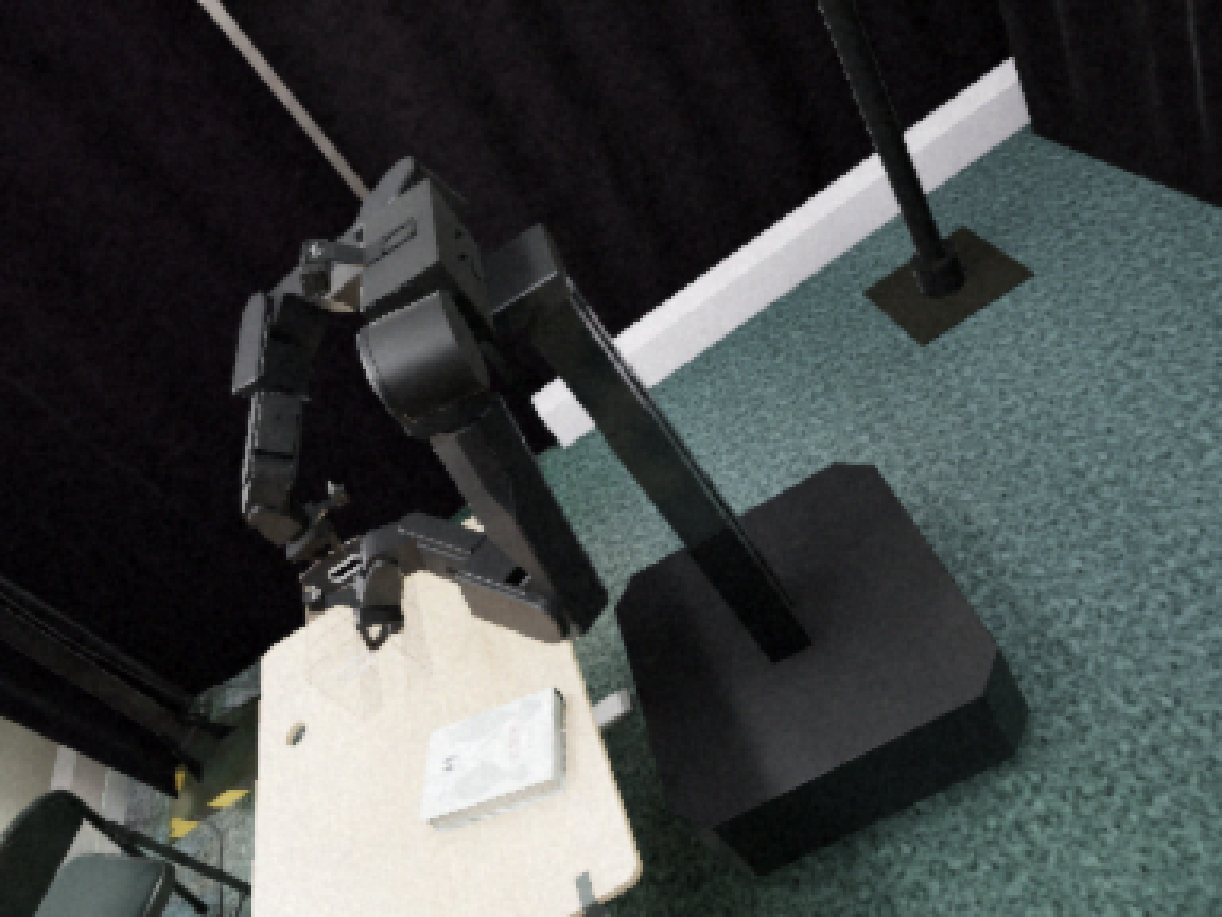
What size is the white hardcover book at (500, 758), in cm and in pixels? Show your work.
Real size ≈ 22.1 cm
Edge pixels: (423, 784), (566, 737)
Apparent size = sqrt((566 - 423)^2 + (784 - 737)^2) = 151 px
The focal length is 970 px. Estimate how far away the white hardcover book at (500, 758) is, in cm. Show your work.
Depth = focal length * real size / apparent size = 970 * 22.1 / 151 = 142.0 cm
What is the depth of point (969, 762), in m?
1.604
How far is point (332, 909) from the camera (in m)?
1.363
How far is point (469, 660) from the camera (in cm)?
155.3
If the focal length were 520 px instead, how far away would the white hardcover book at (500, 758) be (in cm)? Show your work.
Depth = focal length * real size / apparent size = 520 * 22.1 / 151 = 76.1 cm
